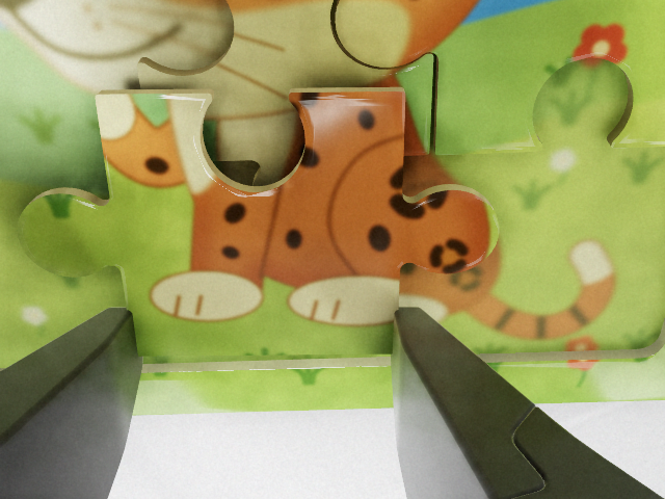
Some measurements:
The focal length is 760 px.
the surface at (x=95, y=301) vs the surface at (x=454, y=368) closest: The surface at (x=454, y=368).
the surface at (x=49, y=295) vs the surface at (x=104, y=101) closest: The surface at (x=104, y=101).
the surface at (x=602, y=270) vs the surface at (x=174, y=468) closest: The surface at (x=602, y=270).
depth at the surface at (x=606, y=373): 134 mm.
